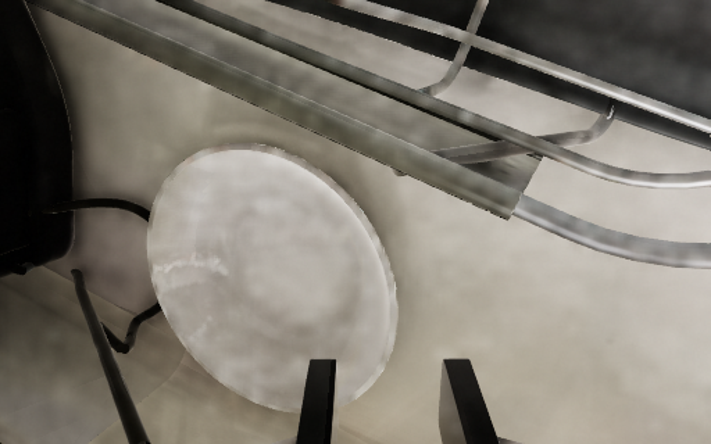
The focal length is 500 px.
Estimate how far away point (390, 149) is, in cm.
9.2
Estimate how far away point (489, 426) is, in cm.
10.2
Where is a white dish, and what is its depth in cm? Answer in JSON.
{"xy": [289, 278], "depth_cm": 26.1}
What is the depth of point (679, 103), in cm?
14.6
